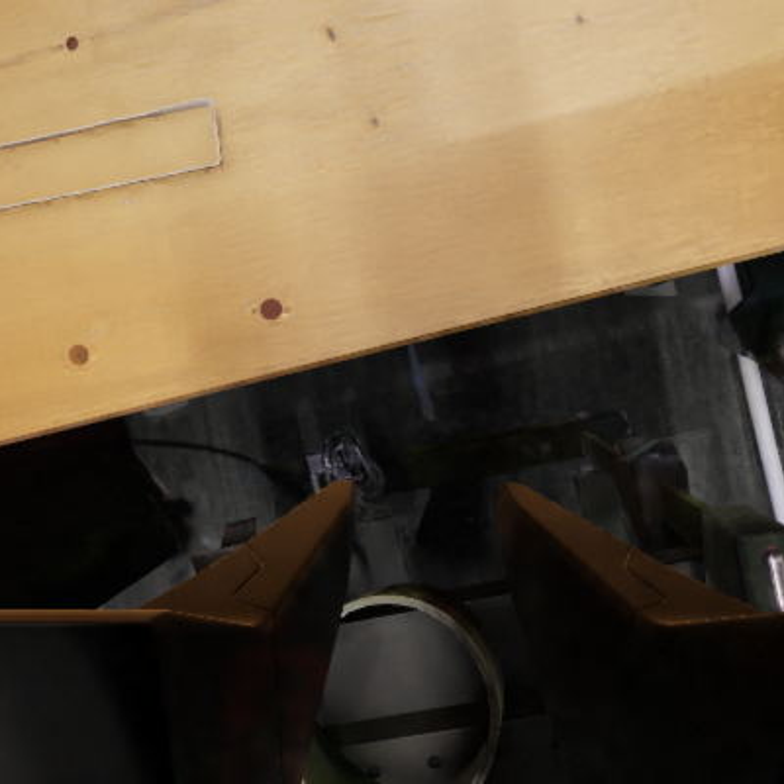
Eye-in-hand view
What vertical jog, in the tool frame, puts the fingertips in line with the thin curved ring @ column 477, row 643? (Unit: inches) Just the number. Positive means up. Answer: -3.7
What vertical jog, in the tool frame, puts the fingertips in line with pixel column 728, row 0? (Unit: inches) Just the number. Count up as positive. Answer: 5.3
What vertical jog, in the tool frame, puts the fingertips in line with pixel column 457, row 32? (Unit: inches) Just the number. Positive means up. Answer: 5.0
What vertical jog, in the tool frame, puts the fingertips in line with pixel column 347, row 700? (Unit: inches) Just the number. Use signs: + is up. Answer: -5.5
Left or right: where is the thin curved ring @ column 477, row 643 relative to the jaws? Answer: right
how far in front of the tool tip is the thin curved ring @ column 477, row 643, along the approach
(Unit: inches) Just the number. Answer: 2.3
